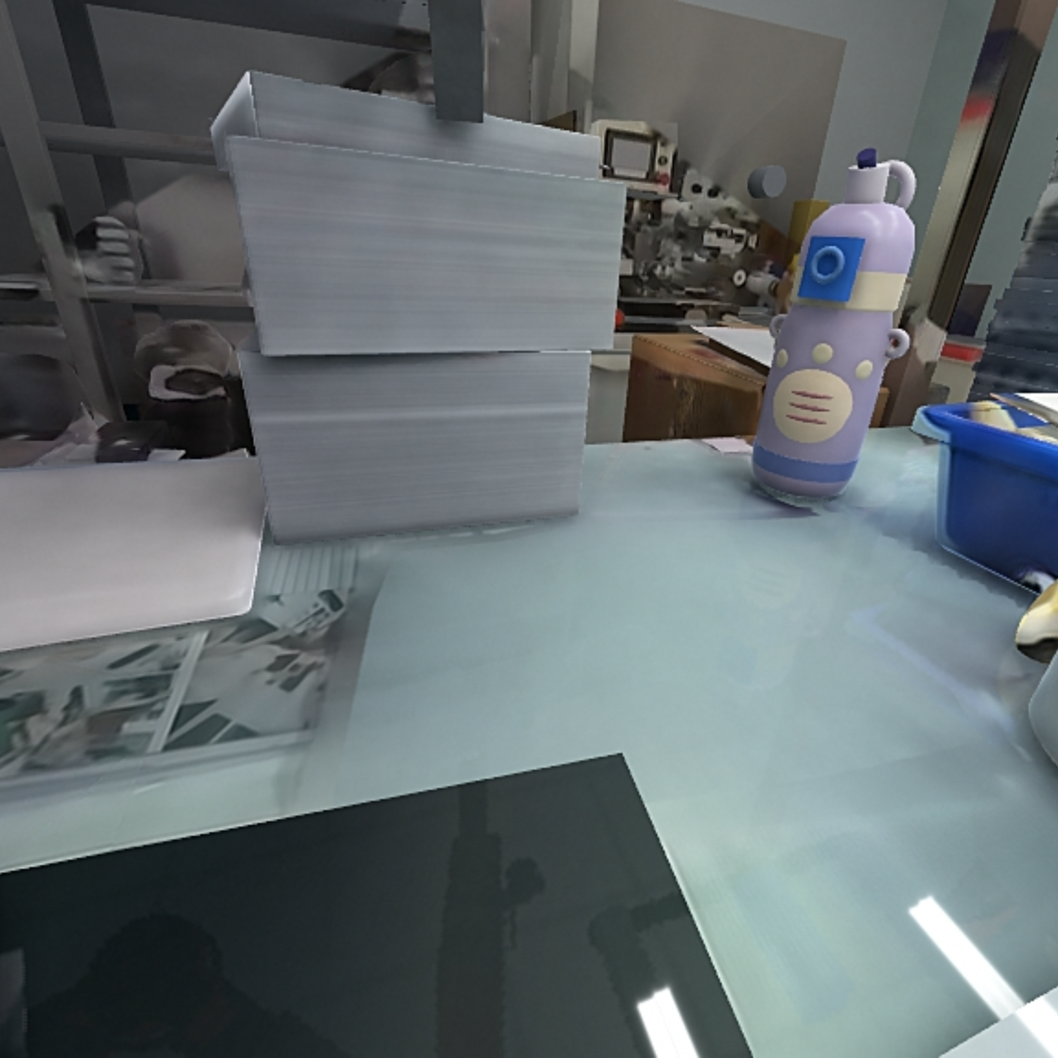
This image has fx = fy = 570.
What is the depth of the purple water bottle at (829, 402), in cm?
36.5
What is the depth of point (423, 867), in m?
0.154
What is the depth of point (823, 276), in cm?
34.3
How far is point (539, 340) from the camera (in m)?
0.302
